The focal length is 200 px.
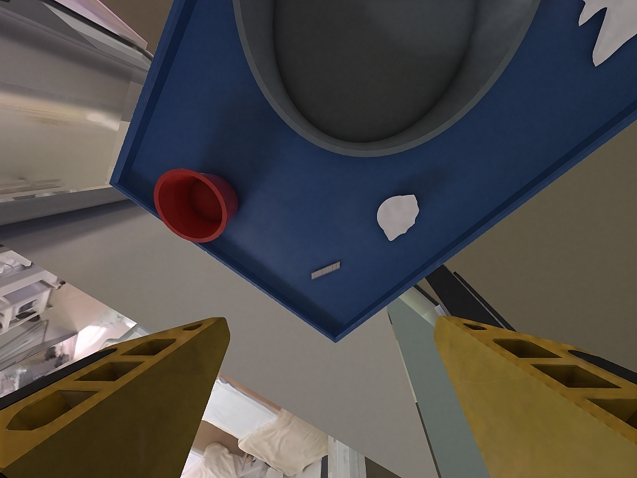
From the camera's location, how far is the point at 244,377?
1.359 feet

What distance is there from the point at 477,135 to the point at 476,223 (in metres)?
0.086

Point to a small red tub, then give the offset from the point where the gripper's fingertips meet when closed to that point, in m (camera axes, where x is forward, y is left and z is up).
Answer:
[185,213], offset (0.128, 0.151, 0.068)

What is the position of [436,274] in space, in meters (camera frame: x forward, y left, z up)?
(0.379, -0.223, -0.068)

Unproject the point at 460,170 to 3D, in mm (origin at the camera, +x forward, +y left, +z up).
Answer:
(195, -139, 67)

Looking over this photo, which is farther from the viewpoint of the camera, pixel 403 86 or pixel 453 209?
pixel 453 209

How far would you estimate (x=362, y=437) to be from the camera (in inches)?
19.56

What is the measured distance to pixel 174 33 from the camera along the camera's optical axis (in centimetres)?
16.7

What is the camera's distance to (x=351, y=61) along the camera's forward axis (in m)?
0.166

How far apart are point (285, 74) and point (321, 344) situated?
25.85 inches

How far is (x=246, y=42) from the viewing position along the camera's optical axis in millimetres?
132

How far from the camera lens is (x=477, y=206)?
0.678 feet

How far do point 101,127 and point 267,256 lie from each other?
1.599m

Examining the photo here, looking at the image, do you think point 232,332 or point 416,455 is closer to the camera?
point 232,332

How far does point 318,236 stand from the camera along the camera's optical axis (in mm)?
236

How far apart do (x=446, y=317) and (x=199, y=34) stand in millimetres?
276

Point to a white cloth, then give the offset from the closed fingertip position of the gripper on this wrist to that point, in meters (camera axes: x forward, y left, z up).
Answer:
(398, 221), offset (0.108, -0.075, 0.058)

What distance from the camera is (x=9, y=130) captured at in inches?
33.03

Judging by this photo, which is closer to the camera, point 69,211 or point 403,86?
point 403,86
